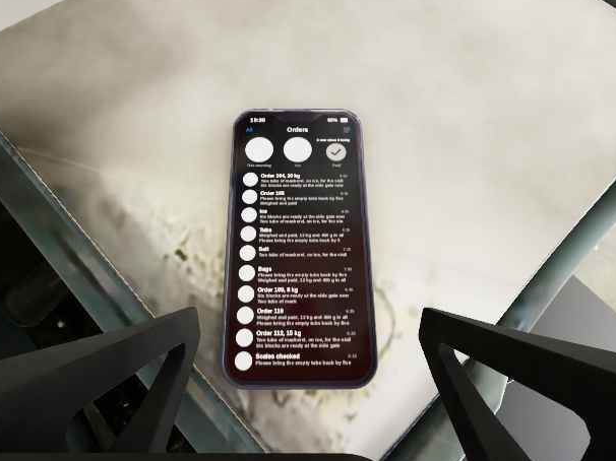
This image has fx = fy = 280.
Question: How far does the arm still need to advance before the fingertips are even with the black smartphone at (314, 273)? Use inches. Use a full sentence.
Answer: The fingertips would draw level with the black smartphone at (314, 273) after a forward move of 1.3 inches.

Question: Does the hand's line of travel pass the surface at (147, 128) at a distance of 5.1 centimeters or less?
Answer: no

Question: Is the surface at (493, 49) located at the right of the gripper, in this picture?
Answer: yes

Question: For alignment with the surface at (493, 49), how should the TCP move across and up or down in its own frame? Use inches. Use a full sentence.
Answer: The in-plane displacement from the gripper axis to the surface at (493, 49) amounts to 4.9 inches to the right and 4.9 inches up.

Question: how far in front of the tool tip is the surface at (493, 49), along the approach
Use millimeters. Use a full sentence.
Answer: The along-axis distance from the fingertips to the surface at (493, 49) works out to 127 millimeters.

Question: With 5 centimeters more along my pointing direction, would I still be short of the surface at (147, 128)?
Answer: yes

